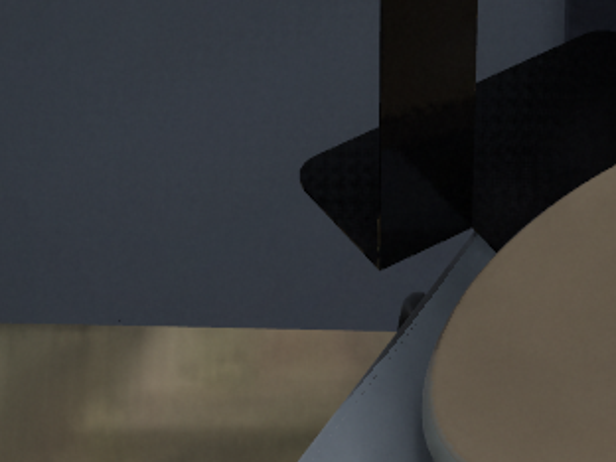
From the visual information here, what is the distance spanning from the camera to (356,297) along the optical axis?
2410 millimetres

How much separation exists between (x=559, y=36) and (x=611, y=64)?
88.4 cm

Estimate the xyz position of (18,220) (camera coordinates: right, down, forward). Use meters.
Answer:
(-0.140, -0.005, 2.311)

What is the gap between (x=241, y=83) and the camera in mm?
2290

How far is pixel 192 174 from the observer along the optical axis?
2.322m

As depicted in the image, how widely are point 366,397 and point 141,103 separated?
3.102 ft

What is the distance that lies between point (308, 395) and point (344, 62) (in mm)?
620

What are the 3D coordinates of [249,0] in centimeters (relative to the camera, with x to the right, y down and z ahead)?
(-2.8, -10.9, 225.5)

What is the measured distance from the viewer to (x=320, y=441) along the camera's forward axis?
4.379ft

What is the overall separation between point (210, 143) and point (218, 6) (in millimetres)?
86

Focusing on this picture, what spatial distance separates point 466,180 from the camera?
1.379 m

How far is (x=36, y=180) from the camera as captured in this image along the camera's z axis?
2.297 meters

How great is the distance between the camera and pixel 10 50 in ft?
7.336

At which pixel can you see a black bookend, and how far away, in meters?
(476,151), 1.416 meters

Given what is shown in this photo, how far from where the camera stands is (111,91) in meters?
2.271
